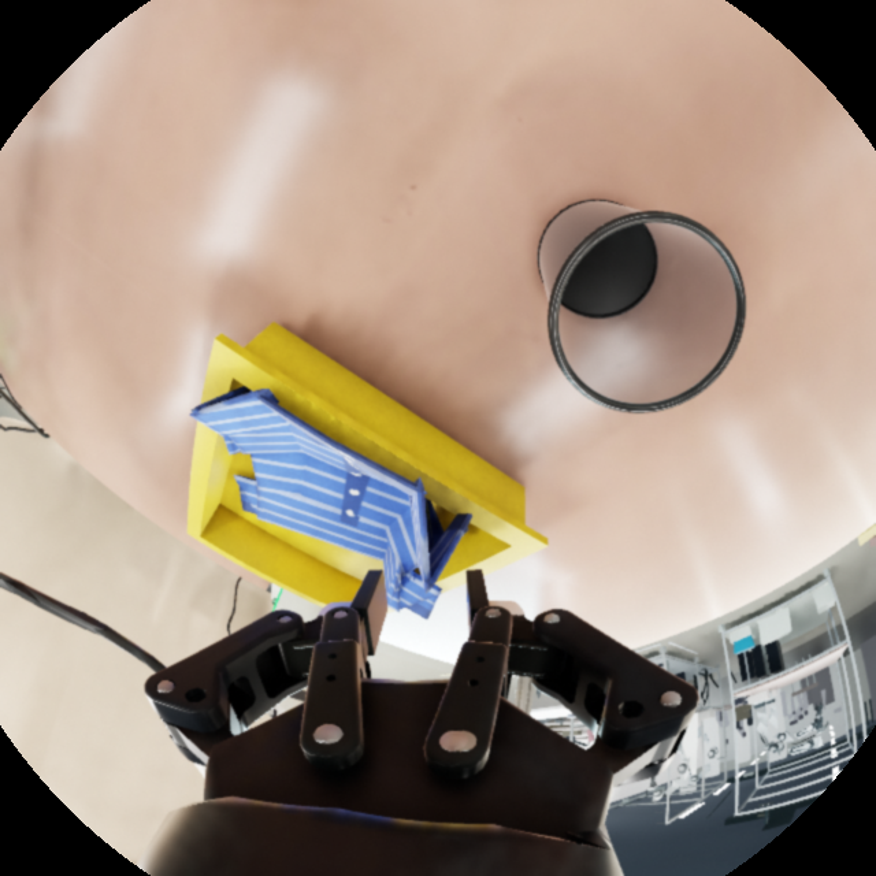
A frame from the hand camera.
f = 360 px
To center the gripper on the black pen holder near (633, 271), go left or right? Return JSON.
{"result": "right"}
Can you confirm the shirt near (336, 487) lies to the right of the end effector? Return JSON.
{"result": false}
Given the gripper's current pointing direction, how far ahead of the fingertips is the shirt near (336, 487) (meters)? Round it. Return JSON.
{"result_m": 0.22}
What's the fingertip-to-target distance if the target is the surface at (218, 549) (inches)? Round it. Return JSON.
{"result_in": 17}
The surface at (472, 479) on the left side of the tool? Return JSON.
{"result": false}
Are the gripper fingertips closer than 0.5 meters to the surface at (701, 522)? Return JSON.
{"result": true}
